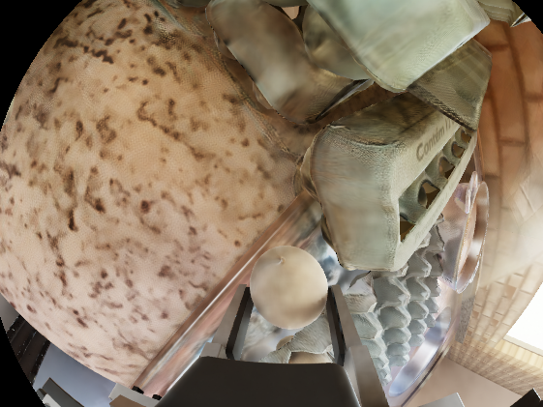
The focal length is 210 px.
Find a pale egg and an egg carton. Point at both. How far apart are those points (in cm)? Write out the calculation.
Pale egg: at (283, 296), depth: about 8.8 cm
Egg carton: at (394, 187), depth: about 9.3 cm
Difference in the image plane: about 7.1 cm
Depth difference = 9.3 - 8.8 = 0.5 cm
Total distance = sqrt(difference in the image plane^2 + depth difference^2) = sqrt(7.1^2 + 0.5^2) = 7.1 cm
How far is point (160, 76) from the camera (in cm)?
9.6
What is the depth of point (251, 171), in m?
0.145
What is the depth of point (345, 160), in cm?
9.9
